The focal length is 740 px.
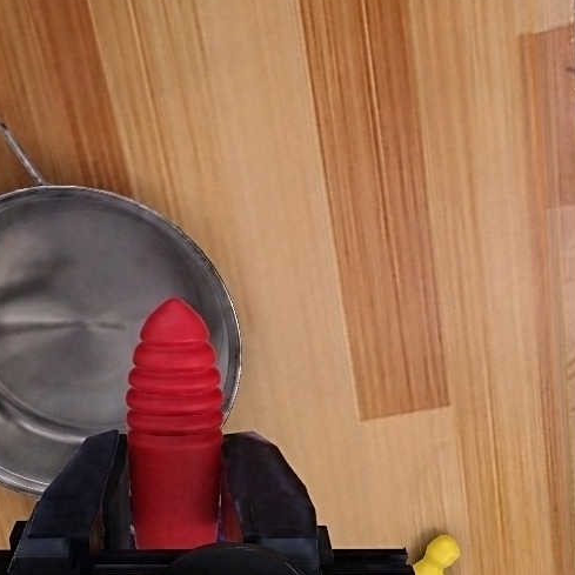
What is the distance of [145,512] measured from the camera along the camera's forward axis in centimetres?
18.1

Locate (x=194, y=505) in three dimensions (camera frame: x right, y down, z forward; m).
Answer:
(-0.023, 0.054, 0.181)

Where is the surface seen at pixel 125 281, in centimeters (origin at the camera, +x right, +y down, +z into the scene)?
(-5.4, -0.2, 24.2)

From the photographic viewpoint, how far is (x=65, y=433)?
0.839 ft

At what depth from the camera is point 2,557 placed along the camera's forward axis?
0.146 meters

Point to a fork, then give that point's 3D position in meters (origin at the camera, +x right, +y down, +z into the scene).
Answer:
(176, 374), at (-0.027, 0.021, 0.173)

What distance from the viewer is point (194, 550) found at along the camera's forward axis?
0.442 feet

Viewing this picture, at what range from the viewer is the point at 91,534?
0.142m

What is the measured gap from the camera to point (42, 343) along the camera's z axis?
0.808 feet

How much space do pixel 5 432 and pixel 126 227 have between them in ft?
0.269

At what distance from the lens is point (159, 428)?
0.174 metres

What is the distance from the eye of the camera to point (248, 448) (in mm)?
179
